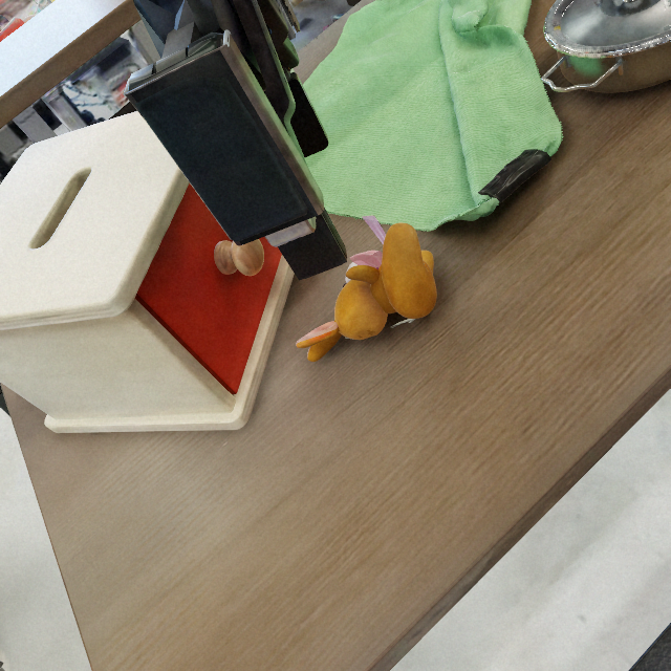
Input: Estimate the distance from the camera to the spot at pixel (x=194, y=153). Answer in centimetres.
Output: approximately 17.6cm
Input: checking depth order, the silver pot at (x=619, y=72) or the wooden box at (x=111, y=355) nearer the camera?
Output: the wooden box
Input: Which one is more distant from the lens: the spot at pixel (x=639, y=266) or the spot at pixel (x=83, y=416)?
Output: the spot at pixel (x=83, y=416)
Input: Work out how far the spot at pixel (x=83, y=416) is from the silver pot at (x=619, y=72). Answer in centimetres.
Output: approximately 36.7cm
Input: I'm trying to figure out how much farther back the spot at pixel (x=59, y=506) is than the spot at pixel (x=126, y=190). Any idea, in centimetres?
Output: approximately 5.0cm
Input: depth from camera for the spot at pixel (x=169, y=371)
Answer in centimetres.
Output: approximately 30.6cm
